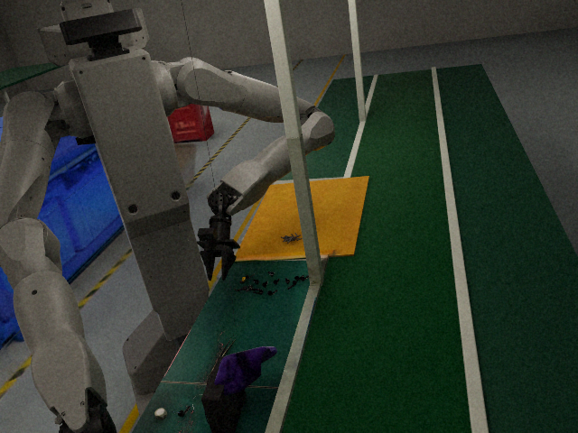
Between the black fume fan at (230, 409) and the point at (373, 330), how much farther out is the latter in m? Return JSON. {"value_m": 0.21}
How far does the point at (336, 400) lie from the point of view of this shot in m? Return JSON. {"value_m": 1.09}
Depth comparison between the point at (114, 59) and the point at (308, 278): which is farther? Return JSON. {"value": "point at (308, 278)"}
What's the z-distance of the point at (4, 416) from the camera in m? Return JSON. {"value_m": 2.25}
what's the real distance the point at (5, 177) to the black fume fan at (230, 409)
Use m. Return JSON. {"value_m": 0.70}
